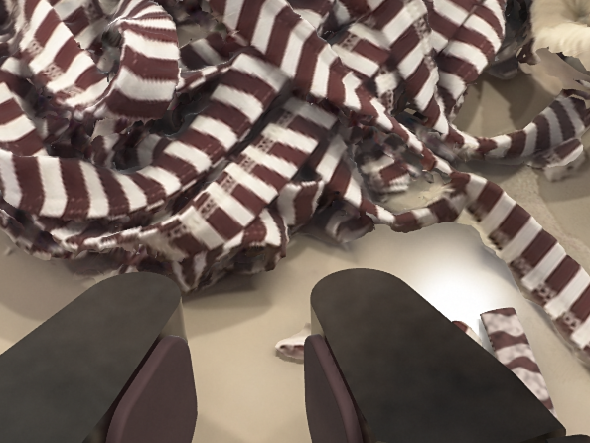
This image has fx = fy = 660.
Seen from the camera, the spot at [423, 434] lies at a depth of 10.1 cm.
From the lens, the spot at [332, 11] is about 22.1 cm away.
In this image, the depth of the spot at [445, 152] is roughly 24.2 cm.
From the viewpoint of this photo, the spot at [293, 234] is 22.7 cm away.
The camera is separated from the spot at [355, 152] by 23.8 cm.
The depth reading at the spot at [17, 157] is 18.1 cm.
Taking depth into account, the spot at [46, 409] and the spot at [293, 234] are 12.9 cm apart.
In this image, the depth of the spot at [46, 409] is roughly 10.8 cm.
